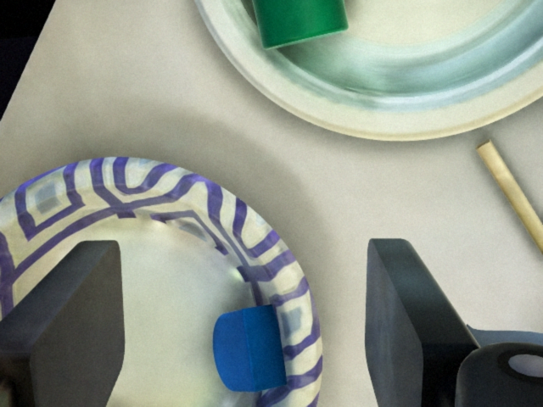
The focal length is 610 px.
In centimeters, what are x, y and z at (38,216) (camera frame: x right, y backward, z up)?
(-8.8, -23.3, -0.5)

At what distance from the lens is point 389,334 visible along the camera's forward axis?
0.08m

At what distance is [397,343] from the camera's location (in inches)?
2.90

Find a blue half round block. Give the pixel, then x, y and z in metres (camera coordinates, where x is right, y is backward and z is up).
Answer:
[243,359], at (-0.011, -0.231, -0.059)

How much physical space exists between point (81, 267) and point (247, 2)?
155 mm

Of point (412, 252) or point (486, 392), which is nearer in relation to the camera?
point (486, 392)

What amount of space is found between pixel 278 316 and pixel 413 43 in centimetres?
11.1

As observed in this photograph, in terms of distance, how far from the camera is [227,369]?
0.24 metres

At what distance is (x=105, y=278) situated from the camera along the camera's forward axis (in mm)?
88

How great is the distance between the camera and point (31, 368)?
6.1 cm

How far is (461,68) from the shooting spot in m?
0.21

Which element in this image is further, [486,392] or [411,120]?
[411,120]

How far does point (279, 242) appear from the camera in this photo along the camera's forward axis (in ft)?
0.73

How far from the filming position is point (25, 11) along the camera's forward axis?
43.3 cm

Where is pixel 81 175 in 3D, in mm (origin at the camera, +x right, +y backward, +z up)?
(-69, -223, 10)

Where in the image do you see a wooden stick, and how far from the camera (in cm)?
[510, 183], 21.6 cm

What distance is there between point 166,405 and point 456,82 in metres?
0.18

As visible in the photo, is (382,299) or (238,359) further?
(238,359)

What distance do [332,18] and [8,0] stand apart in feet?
0.98
